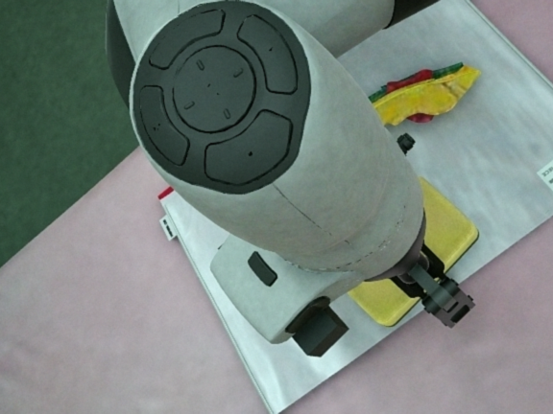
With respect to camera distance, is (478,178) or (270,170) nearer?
(270,170)

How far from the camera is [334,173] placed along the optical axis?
0.248 meters

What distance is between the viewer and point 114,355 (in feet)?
2.108

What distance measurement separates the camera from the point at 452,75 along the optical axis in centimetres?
54.9

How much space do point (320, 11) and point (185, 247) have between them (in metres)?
0.369

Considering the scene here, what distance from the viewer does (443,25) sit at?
0.592 meters

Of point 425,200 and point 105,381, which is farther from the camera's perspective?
point 105,381

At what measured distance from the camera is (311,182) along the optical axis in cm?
24.2

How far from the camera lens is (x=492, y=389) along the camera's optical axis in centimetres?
50.4

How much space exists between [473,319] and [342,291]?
0.200 metres

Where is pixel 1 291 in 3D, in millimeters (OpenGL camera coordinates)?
(-294, -91, -716)

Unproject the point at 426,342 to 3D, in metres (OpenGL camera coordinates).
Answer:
(0.122, -0.111, -0.532)

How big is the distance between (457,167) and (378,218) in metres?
0.264

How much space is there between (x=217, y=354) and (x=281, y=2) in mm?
388

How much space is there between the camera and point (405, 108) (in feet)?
1.837

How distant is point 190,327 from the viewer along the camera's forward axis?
619 millimetres

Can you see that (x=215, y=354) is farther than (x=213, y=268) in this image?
Yes
